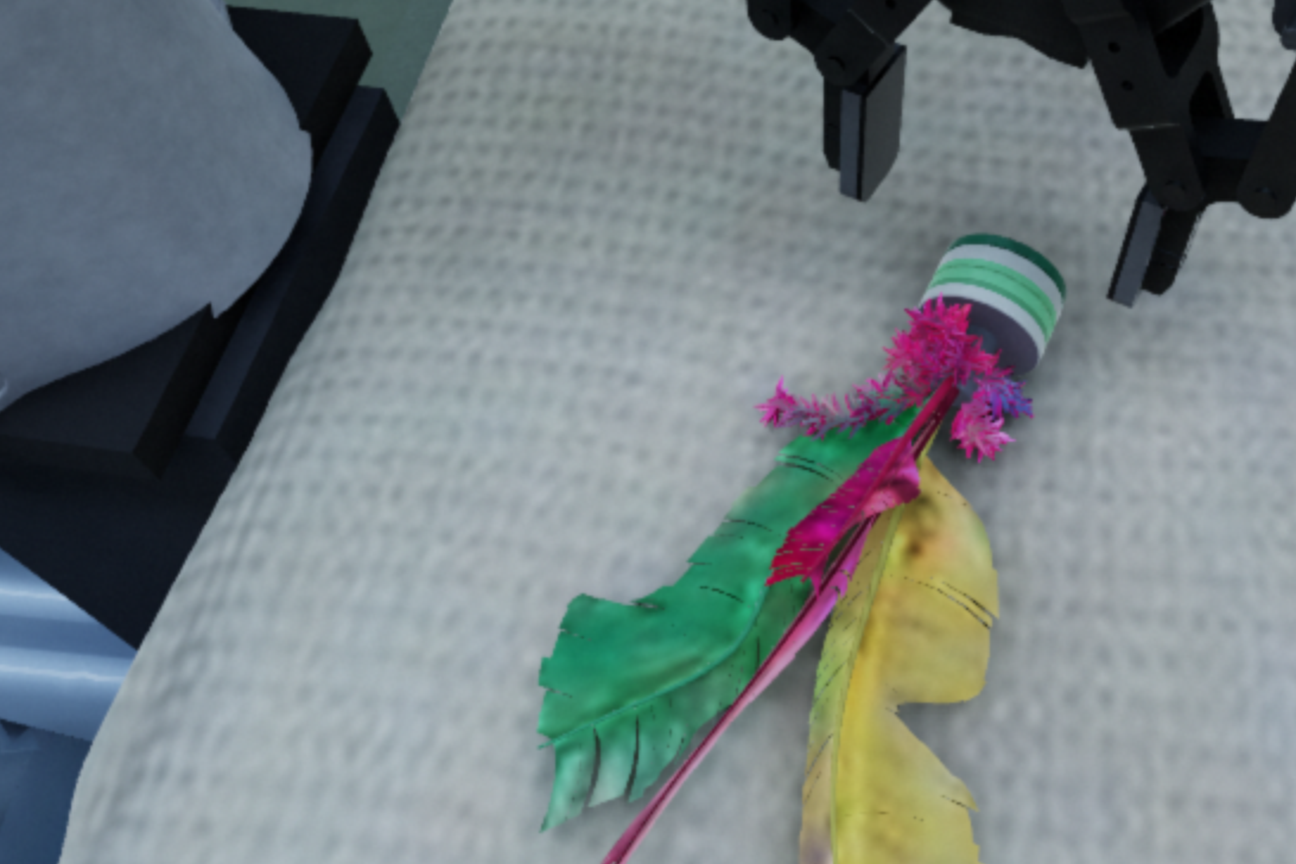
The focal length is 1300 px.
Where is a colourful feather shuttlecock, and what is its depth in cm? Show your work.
Location: (1005, 290)
Edges: (571, 600), (986, 658)
Span in the image = √((986 - 571)² + (658 - 600)²) = 419 px
True span ≈ 10.8 cm
Distance = focal length · true span / span in the image = 1300 · 10.8 / 419 = 33.5 cm
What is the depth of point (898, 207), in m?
0.408
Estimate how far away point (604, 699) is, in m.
0.316
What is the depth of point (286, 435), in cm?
36.9
